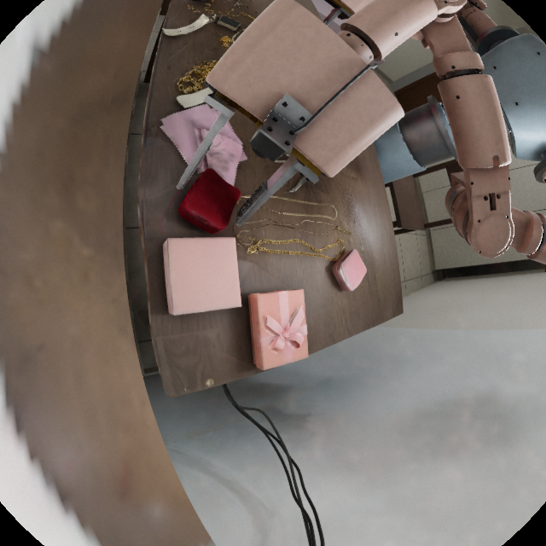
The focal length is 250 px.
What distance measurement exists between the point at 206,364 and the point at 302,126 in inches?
10.02

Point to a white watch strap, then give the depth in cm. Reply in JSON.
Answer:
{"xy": [197, 25], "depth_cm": 26.5}

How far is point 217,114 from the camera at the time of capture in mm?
286

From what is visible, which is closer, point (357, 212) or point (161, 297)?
point (161, 297)

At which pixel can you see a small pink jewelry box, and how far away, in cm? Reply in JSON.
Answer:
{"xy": [346, 269], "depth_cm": 36.8}

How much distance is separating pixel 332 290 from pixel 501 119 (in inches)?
13.07

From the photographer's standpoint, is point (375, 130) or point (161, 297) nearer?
point (375, 130)

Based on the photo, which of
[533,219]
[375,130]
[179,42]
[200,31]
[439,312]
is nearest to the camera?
[375,130]

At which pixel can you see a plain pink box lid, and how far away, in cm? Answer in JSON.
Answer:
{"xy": [189, 282], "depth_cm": 22.6}

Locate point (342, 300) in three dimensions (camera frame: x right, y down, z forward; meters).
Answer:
(0.114, 0.046, 0.391)

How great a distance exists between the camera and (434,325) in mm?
922

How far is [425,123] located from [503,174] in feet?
1.235

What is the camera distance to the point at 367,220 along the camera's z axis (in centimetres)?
45.6

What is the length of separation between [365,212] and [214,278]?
13.73 inches

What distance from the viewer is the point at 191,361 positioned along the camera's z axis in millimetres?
248

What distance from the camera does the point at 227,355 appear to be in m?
0.272

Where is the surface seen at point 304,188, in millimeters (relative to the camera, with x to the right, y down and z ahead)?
(49, -132, 365)

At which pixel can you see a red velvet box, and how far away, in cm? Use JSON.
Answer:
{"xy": [218, 206], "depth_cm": 24.8}

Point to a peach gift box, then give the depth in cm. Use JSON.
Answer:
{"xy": [279, 323], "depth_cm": 28.6}

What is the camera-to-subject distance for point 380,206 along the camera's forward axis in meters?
0.496

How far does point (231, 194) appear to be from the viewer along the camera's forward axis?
10.15 inches

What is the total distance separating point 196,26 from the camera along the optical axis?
0.870 feet
